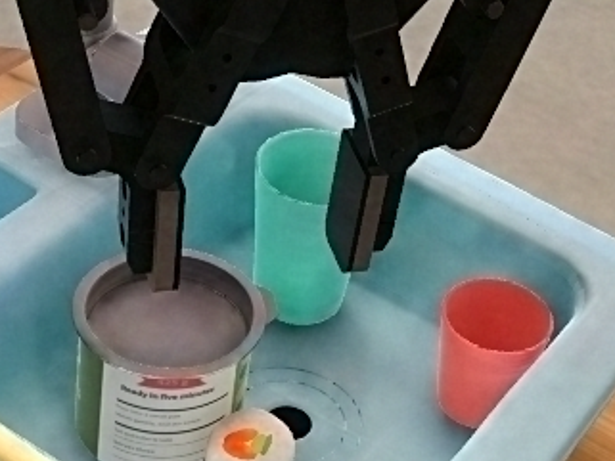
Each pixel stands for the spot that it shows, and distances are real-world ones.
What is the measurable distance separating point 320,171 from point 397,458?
0.12 metres

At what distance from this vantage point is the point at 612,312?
0.57m

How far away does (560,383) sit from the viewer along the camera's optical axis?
1.758ft

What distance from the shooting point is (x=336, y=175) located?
1.407ft

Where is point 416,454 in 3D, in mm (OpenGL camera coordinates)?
(42, -86, -575)

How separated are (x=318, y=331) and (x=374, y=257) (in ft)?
0.14

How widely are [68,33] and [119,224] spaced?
0.249ft

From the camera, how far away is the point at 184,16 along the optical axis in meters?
0.36

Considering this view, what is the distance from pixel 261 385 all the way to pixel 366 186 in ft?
0.68

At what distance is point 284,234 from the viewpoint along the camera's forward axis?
23.11 inches

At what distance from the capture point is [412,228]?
628 mm

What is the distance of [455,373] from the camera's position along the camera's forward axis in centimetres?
57.1

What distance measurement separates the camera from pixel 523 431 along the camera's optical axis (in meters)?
0.52

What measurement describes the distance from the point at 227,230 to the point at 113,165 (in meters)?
0.27

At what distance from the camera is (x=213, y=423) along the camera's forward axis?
1.773 feet

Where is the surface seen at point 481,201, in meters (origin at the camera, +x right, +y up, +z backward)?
(0.072, 0.012, -0.614)

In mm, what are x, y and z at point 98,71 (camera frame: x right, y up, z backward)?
(-78, 60, -575)
